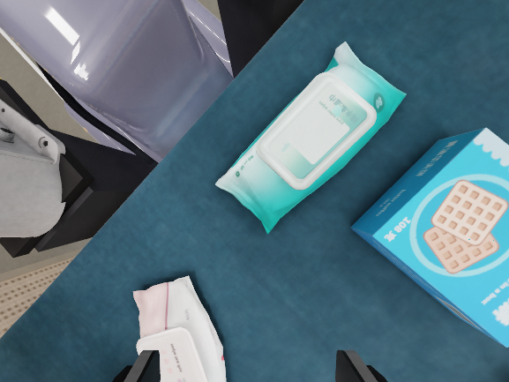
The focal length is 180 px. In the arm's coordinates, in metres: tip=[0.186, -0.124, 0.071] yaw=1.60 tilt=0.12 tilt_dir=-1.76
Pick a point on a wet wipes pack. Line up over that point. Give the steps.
Wet wipes pack: pixel (279, 153)
Where the gripper would land: (253, 254)
Error right in the picture ≈ 0.026 m
Error up in the picture ≈ 0.122 m
Picture right, in the arm's axes = (cos(yaw), sin(yaw)) = (cos(1.60), sin(1.60)) = (-0.029, 1.000)
Picture up, in the arm's axes = (-sin(yaw), cos(yaw)) = (-1.000, -0.029)
Move = error right × picture right + error up × picture up = 0.026 × (-0.029, 1.000) + 0.122 × (-1.000, -0.029) = (-0.123, 0.022) m
Target = tip + move = (0.186, -0.124) + (-0.123, 0.022) = (0.063, -0.102) m
Distance to move = √((-0.123)² + 0.022²) = 0.125 m
Already lined up (within 0.02 m)? 0.125 ≥ 0.02, so no
